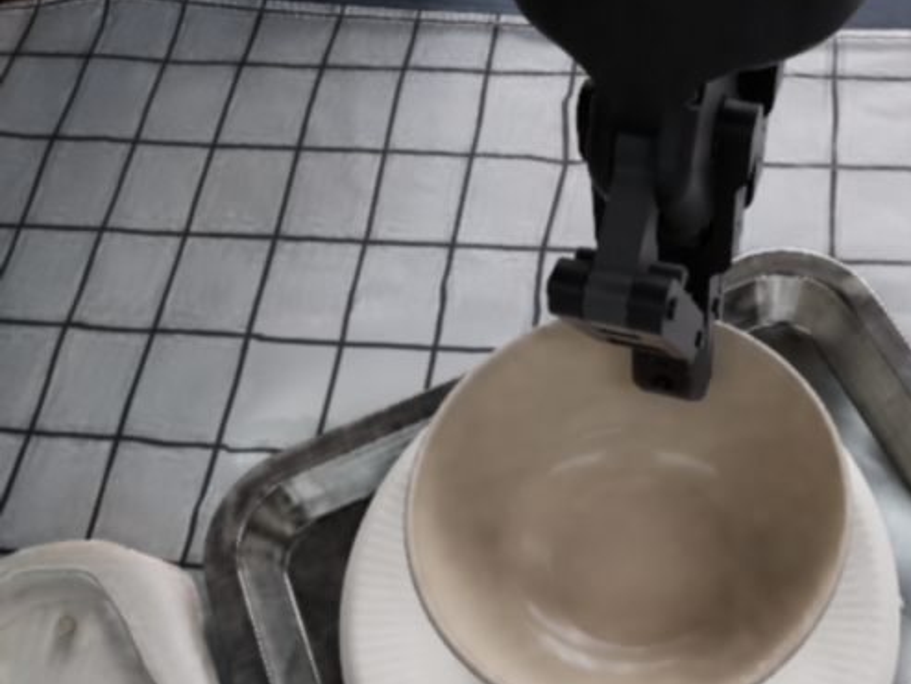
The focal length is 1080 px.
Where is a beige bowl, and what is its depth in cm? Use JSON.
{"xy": [540, 555], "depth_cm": 32.6}
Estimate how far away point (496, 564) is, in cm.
31.8
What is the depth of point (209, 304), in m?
0.440
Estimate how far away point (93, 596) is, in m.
0.371
